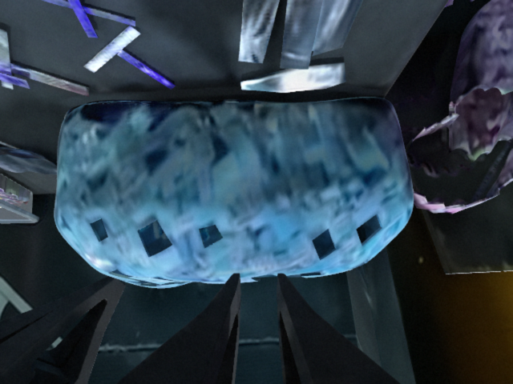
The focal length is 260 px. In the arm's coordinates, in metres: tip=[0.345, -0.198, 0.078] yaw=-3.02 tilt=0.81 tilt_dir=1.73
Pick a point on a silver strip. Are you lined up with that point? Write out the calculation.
Silver strip: at (264, 18)
Spot straight below the gripper: (250, 89)
Error right in the picture ≈ 0.008 m
Error up in the picture ≈ 0.040 m
Picture right, in the arm's axes = (cos(yaw), sin(yaw)) = (cos(-3.02), sin(-3.02)) = (-0.993, -0.121)
Picture up, in the arm's axes = (-sin(yaw), cos(yaw)) = (0.121, -0.993)
Move = error right × picture right + error up × picture up = 0.008 × (-0.993, -0.121) + 0.040 × (0.121, -0.993) = (-0.003, -0.041) m
Target = tip + move = (0.345, -0.198) + (-0.003, -0.041) = (0.342, -0.239) m
Length of the move = √((-0.003)² + (-0.041)²) = 0.041 m
Lined up (within 0.02 m)? 0.041 ≥ 0.02, so no
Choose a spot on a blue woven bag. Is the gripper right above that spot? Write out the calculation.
Blue woven bag: at (305, 215)
Spot straight below the gripper: (250, 89)
Error right in the picture ≈ 0.028 m
Error up in the picture ≈ -0.013 m
Picture right, in the arm's axes = (cos(yaw), sin(yaw)) = (cos(-3.02), sin(-3.02)) = (-0.993, -0.121)
Picture up, in the arm's axes = (-sin(yaw), cos(yaw)) = (0.121, -0.993)
Move = error right × picture right + error up × picture up = 0.028 × (-0.993, -0.121) + (-0.013) × (0.121, -0.993) = (-0.029, 0.010) m
Target = tip + move = (0.345, -0.198) + (-0.029, 0.010) = (0.316, -0.188) m
Length of the move = √((-0.029)² + 0.010²) = 0.031 m
Lined up (within 0.02 m)? 0.031 ≥ 0.02, so no
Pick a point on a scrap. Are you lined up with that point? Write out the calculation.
Scrap: at (14, 68)
Spot straight below the gripper: (250, 89)
Error right in the picture ≈ -0.123 m
Error up in the picture ≈ 0.019 m
Picture right, in the arm's axes = (cos(yaw), sin(yaw)) = (cos(-3.02), sin(-3.02)) = (-0.993, -0.121)
Picture up, in the arm's axes = (-sin(yaw), cos(yaw)) = (0.121, -0.993)
Move = error right × picture right + error up × picture up = -0.123 × (-0.993, -0.121) + 0.019 × (0.121, -0.993) = (0.124, -0.004) m
Target = tip + move = (0.345, -0.198) + (0.124, -0.004) = (0.469, -0.202) m
Length of the move = √(0.124² + (-0.004)²) = 0.124 m
Lined up (within 0.02 m)? 0.124 ≥ 0.02, so no
